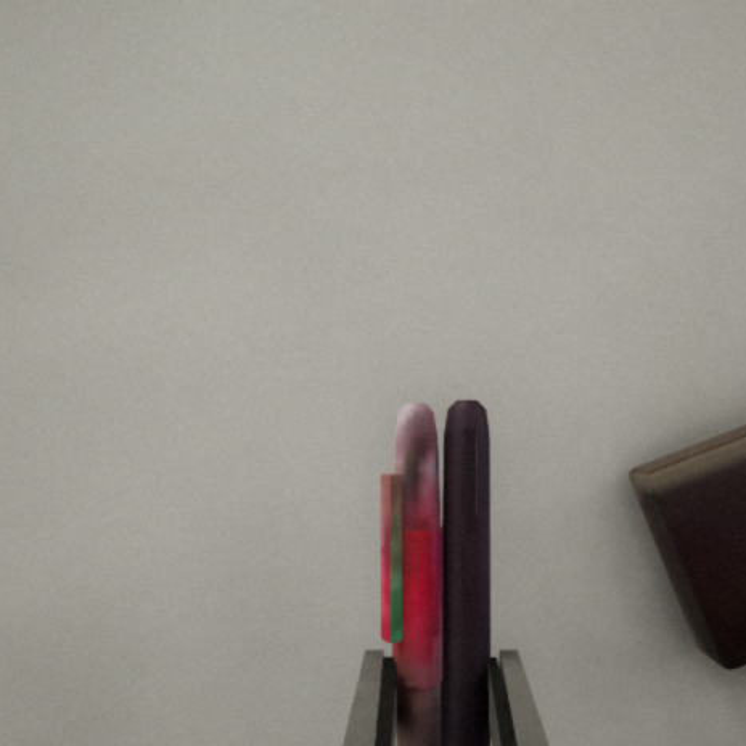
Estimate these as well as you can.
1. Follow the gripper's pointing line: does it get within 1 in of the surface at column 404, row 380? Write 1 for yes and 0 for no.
0
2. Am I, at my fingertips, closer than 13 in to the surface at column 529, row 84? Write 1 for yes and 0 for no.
1
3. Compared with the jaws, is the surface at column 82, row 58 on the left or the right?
Left
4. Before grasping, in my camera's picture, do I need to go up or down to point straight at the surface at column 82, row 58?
Up
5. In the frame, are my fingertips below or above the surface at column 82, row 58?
Below
